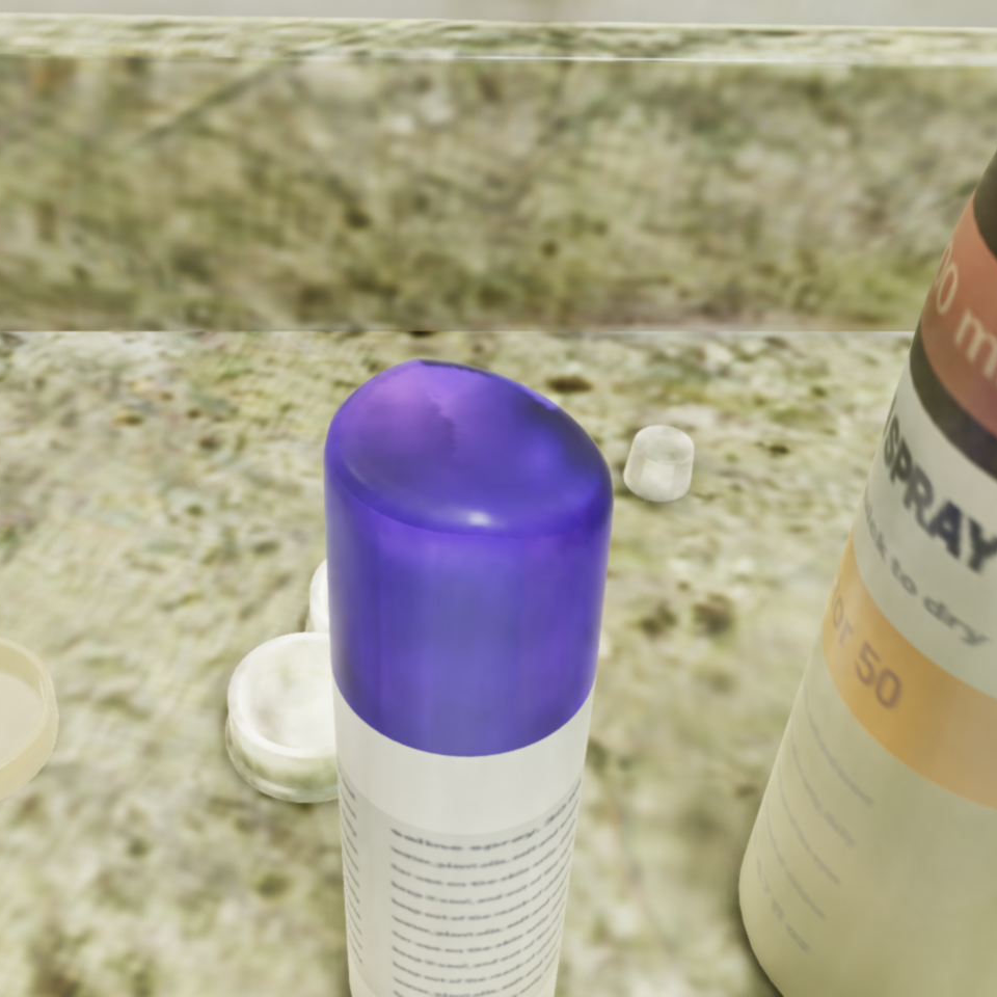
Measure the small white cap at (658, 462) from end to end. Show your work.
Real span ≈ 1.8 cm
Edges: (653, 501), (664, 425)
Apparent span = sqrt((664 - 653)^2 + (501 - 425)^2) = 77 px
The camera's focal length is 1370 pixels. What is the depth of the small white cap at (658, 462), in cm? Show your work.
Depth = focal length * real span / apparent span = 1370 * 1.8 / 77 = 32.0 cm
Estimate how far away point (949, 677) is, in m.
0.168
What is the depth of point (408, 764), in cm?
17.0
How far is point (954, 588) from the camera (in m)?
0.161
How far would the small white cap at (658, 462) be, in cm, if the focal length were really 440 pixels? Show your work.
Depth = focal length * real span / apparent span = 440 * 1.8 / 77 = 10.3 cm
